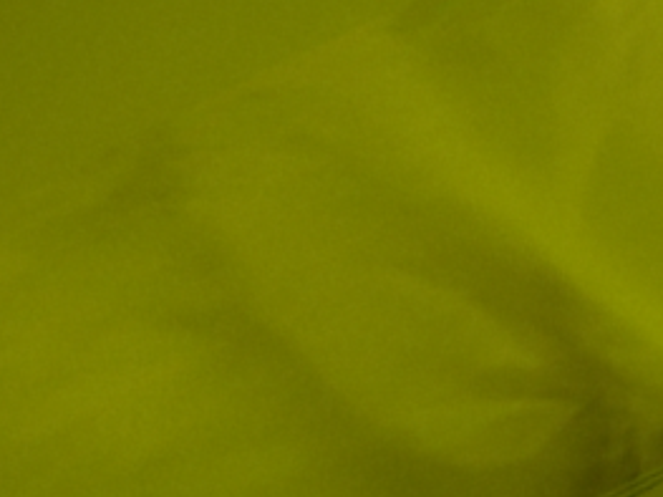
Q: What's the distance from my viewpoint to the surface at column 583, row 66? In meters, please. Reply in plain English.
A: The depth is 0.542 m.
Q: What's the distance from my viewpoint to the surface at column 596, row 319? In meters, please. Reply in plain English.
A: The depth is 0.544 m.
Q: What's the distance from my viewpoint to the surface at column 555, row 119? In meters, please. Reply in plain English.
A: The depth is 0.529 m.
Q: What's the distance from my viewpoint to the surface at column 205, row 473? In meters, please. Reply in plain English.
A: The depth is 0.441 m.
